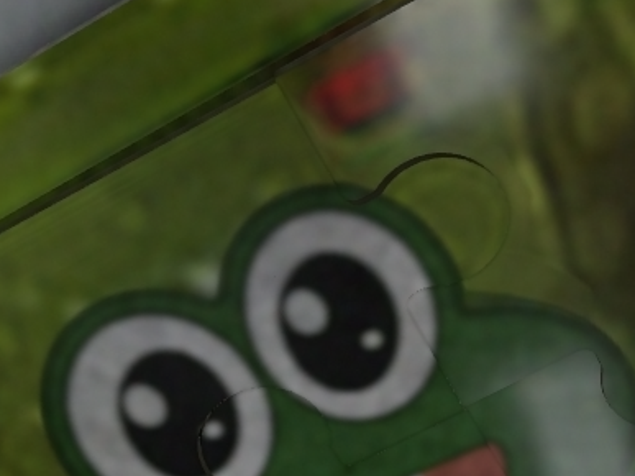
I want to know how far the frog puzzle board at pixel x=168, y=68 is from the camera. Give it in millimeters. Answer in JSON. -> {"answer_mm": 101}
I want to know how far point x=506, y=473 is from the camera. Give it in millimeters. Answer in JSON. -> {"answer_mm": 120}
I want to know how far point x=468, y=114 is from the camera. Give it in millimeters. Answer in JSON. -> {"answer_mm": 104}
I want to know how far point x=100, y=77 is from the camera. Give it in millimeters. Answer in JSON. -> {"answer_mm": 101}
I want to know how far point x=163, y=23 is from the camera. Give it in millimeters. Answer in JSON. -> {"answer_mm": 99}
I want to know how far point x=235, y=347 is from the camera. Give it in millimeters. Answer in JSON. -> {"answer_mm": 112}
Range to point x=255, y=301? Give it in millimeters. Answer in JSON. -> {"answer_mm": 110}
